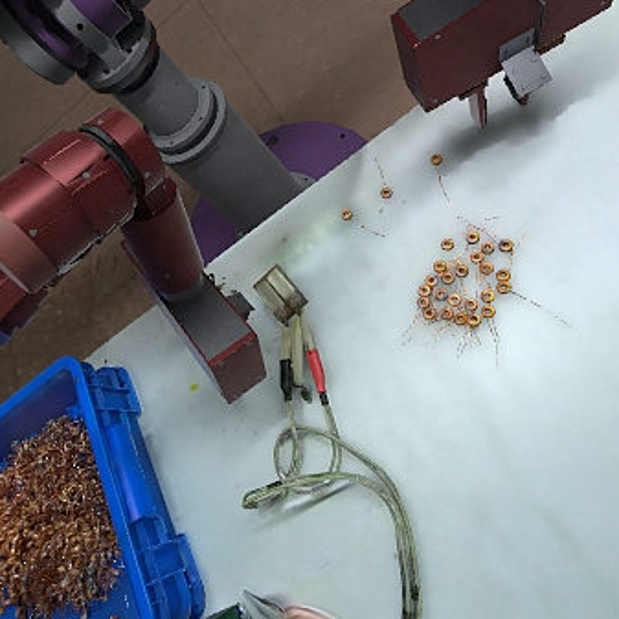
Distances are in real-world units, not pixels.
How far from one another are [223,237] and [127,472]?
755 mm

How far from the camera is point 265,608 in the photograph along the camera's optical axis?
0.469 metres

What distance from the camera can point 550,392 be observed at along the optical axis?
44.1cm

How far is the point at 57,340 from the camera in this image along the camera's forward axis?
5.493ft

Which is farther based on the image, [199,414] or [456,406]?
[199,414]

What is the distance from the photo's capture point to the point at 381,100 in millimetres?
1430

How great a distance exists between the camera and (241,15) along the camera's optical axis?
1.757 metres

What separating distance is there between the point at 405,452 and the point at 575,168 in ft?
1.107

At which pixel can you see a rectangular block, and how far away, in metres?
(281,305), 0.537 metres

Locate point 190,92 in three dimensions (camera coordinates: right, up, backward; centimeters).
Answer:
(-18.7, 33.5, -64.4)

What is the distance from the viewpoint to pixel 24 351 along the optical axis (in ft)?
5.659

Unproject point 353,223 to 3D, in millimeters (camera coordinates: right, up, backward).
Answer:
(50, 108, -547)

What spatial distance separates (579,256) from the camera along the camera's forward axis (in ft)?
1.504

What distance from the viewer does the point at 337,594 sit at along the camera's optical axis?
460 millimetres

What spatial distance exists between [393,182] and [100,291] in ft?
4.777

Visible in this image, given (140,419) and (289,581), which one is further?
(140,419)

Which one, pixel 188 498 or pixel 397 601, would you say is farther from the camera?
pixel 188 498

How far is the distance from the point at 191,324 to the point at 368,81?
139.0cm
